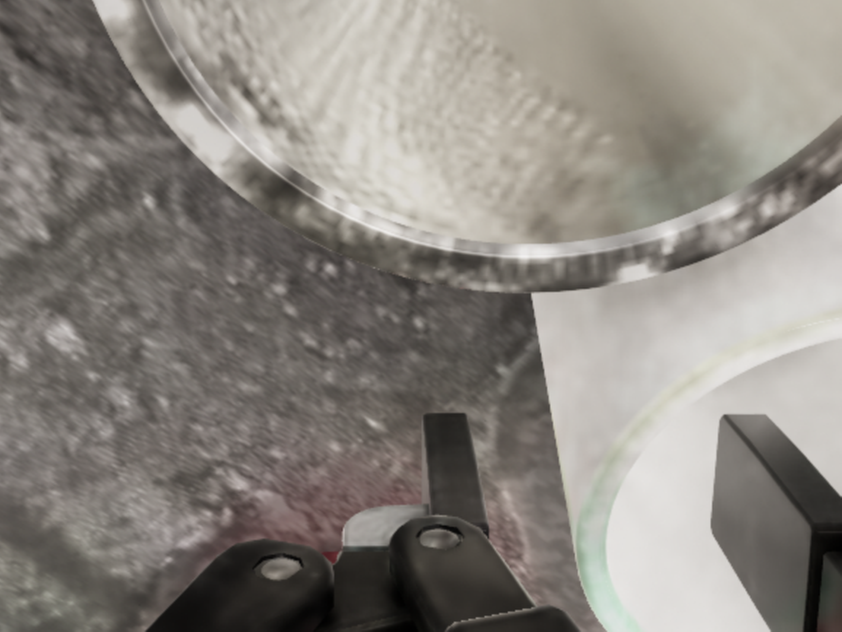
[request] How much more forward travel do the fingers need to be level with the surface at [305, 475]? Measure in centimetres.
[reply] 9.0
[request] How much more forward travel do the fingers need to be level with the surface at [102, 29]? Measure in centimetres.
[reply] 5.9
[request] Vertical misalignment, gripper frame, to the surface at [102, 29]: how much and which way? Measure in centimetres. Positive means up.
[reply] +6.6
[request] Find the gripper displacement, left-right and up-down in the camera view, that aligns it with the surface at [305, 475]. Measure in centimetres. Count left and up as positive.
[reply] [+5.3, -4.7]
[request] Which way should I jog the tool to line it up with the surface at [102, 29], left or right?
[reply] left
